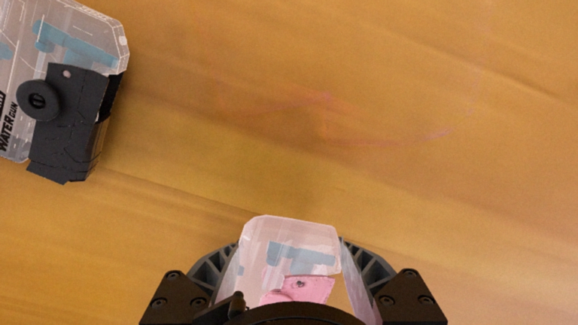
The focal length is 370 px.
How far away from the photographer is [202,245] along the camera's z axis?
263 mm

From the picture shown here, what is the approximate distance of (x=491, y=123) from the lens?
0.226 meters

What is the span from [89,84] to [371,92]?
0.151 metres

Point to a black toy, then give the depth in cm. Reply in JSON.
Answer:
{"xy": [53, 147], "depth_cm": 20.0}

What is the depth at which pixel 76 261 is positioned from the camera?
267mm

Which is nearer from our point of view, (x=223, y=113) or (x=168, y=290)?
(x=168, y=290)

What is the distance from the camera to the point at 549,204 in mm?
251

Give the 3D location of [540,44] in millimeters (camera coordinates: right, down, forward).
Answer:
(139, -65, 206)

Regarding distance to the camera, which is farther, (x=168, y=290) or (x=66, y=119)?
(x=66, y=119)

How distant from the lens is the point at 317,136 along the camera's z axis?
228 mm

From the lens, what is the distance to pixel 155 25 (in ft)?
0.654

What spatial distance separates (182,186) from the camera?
24.2 cm

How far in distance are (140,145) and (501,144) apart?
0.223 metres

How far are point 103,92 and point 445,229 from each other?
230mm

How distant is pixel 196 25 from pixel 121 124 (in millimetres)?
75

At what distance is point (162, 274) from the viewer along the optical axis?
0.898 feet

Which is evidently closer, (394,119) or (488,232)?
(394,119)

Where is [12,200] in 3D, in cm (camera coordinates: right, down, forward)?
(-18.1, 2.5, 24.5)
